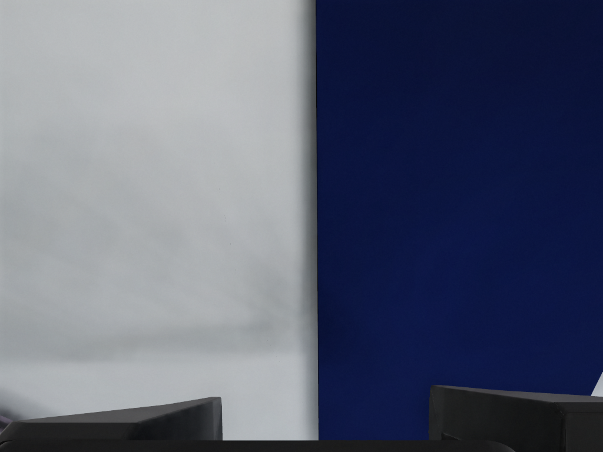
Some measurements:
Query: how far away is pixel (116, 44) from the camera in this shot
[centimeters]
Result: Approximately 14.7 cm
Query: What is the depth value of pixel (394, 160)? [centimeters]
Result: Approximately 15.7 cm
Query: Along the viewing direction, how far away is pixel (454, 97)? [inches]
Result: Approximately 5.9 in
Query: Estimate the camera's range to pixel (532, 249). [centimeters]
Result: Approximately 17.0 cm
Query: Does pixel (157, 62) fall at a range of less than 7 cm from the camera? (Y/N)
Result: N
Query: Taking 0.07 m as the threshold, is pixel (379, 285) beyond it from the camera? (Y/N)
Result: Y
